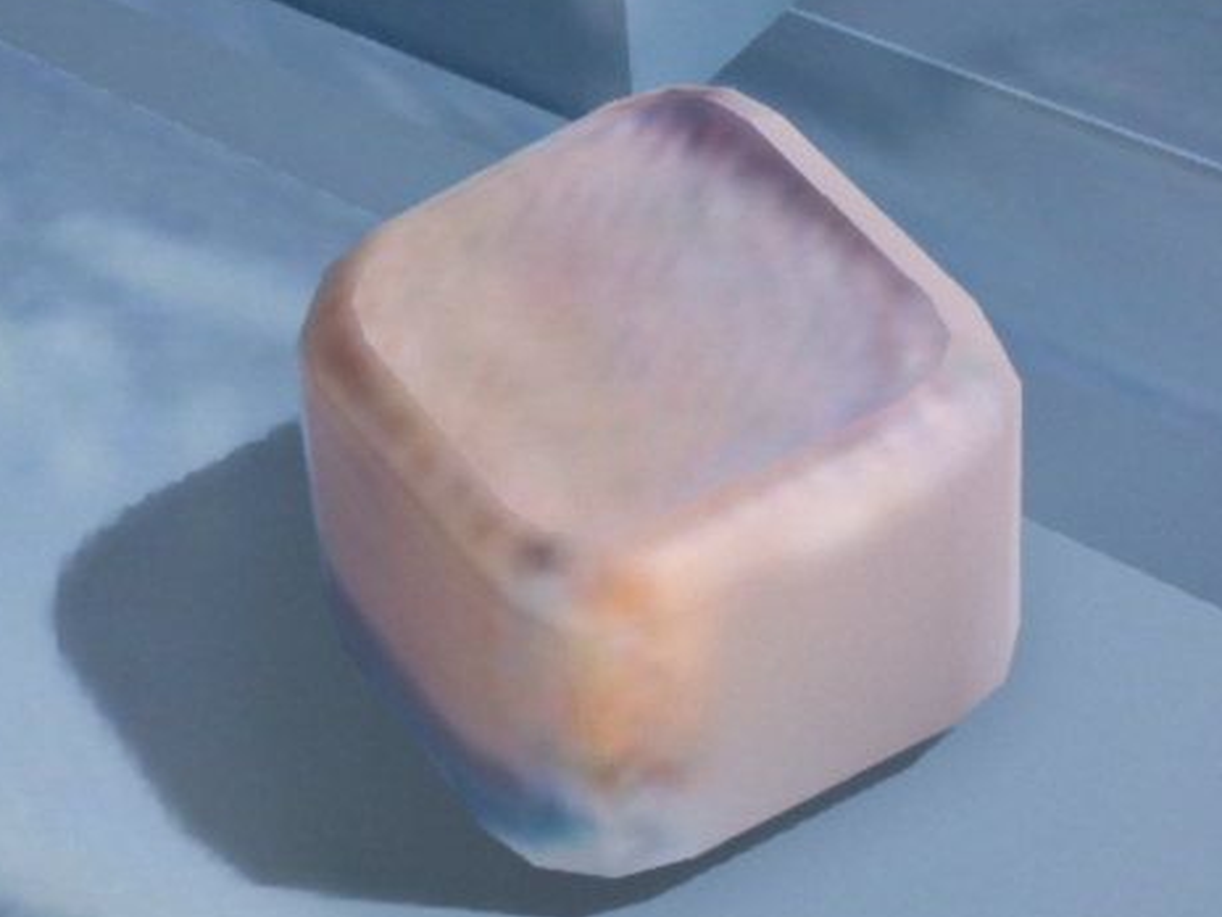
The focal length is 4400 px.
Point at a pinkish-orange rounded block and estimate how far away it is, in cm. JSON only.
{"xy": [517, 412], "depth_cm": 31.9}
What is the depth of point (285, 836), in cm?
33.8
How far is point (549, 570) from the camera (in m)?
0.308
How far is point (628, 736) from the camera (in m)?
0.316
